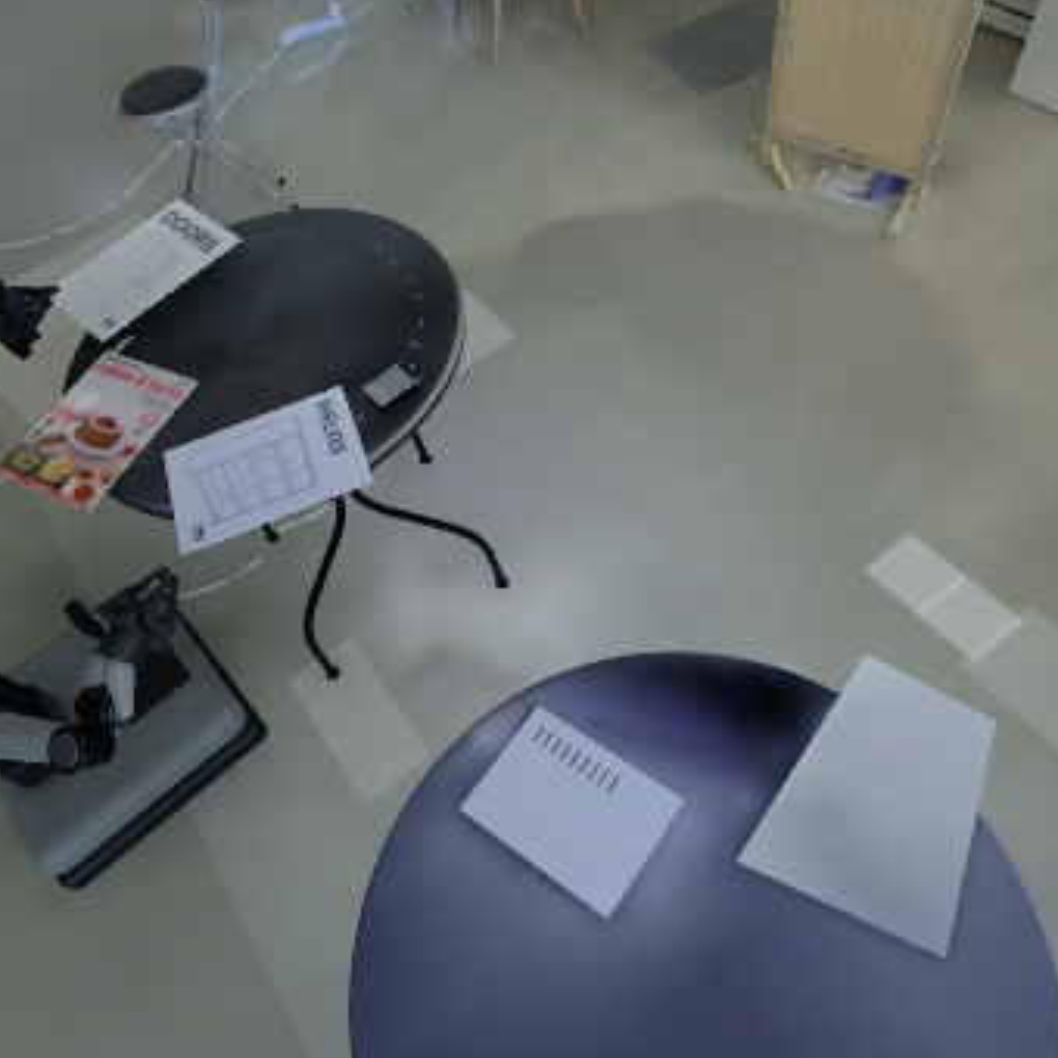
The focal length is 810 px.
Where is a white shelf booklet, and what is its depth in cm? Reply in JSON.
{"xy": [278, 462], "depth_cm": 122.0}
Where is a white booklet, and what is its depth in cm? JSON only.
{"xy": [126, 266], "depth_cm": 142.9}
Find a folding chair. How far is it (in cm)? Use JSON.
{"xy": [172, 85], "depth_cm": 238.1}
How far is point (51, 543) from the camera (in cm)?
216.3
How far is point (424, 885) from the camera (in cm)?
88.9
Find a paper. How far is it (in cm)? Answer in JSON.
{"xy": [875, 767], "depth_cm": 87.6}
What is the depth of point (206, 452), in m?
1.251
